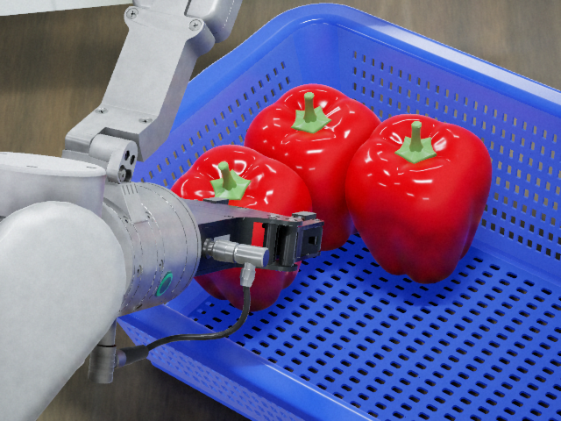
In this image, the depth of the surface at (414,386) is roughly 117.4 centimetres.
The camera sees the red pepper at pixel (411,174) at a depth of 117.0 centimetres.
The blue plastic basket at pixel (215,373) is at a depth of 114.3 centimetres.
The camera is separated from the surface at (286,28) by 126.5 centimetres.
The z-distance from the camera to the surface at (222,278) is 118.3 centimetres.
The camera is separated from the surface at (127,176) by 89.9 centimetres.
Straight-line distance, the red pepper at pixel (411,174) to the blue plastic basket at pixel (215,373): 15.6 centimetres.
